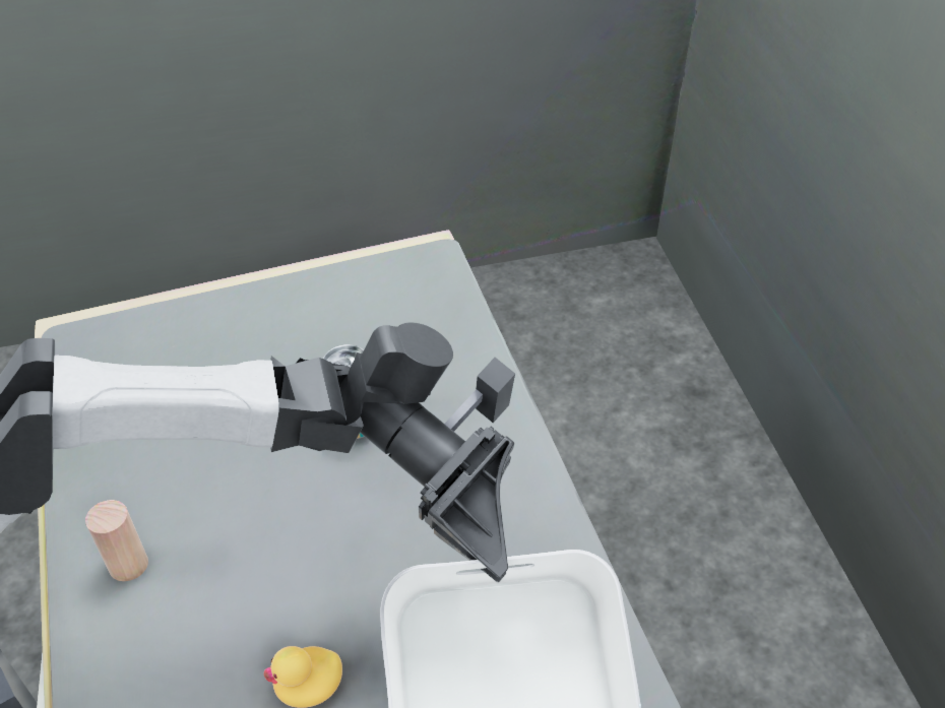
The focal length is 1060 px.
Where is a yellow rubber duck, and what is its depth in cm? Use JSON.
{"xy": [302, 689], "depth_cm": 107.3}
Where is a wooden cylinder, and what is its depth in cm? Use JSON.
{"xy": [114, 515], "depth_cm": 114.3}
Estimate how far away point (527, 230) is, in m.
2.722
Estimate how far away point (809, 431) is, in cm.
216.4
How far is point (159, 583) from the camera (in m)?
1.193
